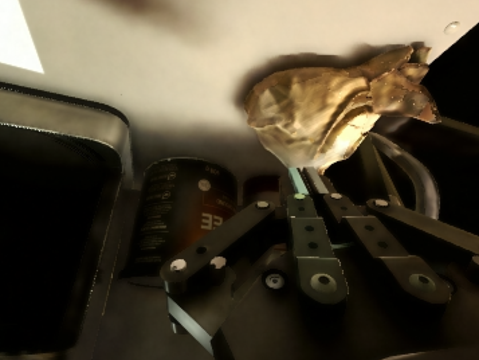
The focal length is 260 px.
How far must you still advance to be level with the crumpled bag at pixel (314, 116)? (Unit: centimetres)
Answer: 8.2
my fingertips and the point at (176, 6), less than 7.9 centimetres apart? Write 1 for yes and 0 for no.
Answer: 0
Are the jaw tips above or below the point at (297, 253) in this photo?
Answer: above
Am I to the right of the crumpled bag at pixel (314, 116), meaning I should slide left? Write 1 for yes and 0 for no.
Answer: 0
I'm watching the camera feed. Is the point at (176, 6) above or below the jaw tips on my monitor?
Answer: above
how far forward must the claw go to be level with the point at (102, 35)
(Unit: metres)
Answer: 0.088
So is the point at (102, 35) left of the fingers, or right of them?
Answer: left
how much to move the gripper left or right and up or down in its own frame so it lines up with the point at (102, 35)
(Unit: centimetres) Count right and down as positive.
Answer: (-15.6, -8.9)
